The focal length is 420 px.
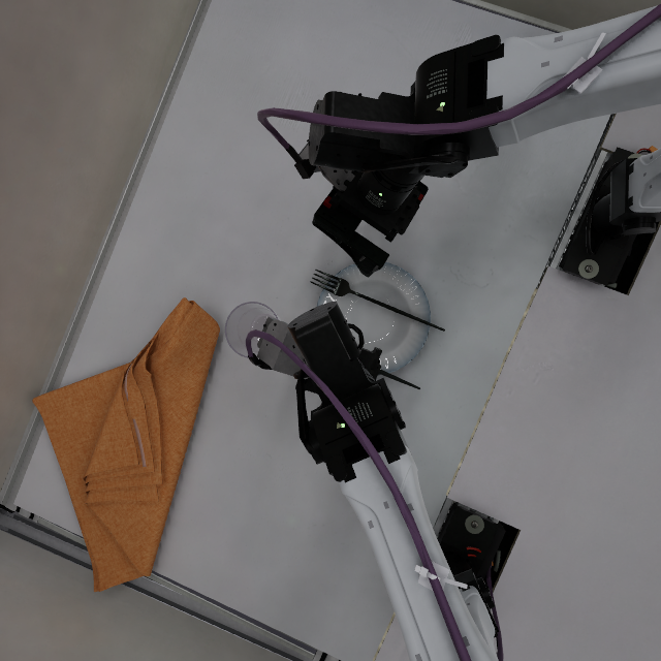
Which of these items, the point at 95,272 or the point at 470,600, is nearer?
the point at 470,600

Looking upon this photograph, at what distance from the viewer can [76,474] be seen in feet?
2.42

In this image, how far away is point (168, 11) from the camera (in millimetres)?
692

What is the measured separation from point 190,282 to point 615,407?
72.3 cm

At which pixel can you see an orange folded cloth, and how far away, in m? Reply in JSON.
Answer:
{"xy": [107, 444], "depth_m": 0.702}

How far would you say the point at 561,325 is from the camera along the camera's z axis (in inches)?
26.24

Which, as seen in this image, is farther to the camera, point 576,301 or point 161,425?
point 161,425

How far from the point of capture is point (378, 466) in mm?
315

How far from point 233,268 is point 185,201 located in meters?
0.14

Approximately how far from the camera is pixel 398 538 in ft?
1.01

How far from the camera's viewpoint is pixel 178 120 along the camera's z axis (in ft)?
2.40

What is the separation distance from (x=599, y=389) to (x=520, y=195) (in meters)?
0.33

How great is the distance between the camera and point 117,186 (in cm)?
74.5

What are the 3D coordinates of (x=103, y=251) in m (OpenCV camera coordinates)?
(-0.414, -0.144, 0.768)

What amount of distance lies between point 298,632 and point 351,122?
0.78 metres

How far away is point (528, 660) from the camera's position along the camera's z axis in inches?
26.46

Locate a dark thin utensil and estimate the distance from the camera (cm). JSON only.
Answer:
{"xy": [340, 289], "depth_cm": 66.5}

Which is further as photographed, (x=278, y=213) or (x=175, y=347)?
(x=278, y=213)

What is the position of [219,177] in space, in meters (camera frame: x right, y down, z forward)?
(-0.192, -0.265, 0.725)
